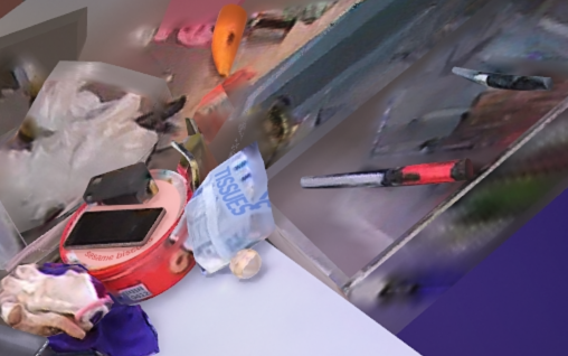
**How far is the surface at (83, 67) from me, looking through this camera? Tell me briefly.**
Depth: 9.5 feet.

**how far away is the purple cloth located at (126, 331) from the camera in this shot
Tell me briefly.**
It's 7.9 feet away.

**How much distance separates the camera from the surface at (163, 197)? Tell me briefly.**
The camera is 8.3 feet from the surface at (163, 197).

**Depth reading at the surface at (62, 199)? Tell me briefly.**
It's roughly 9.0 feet from the lens.

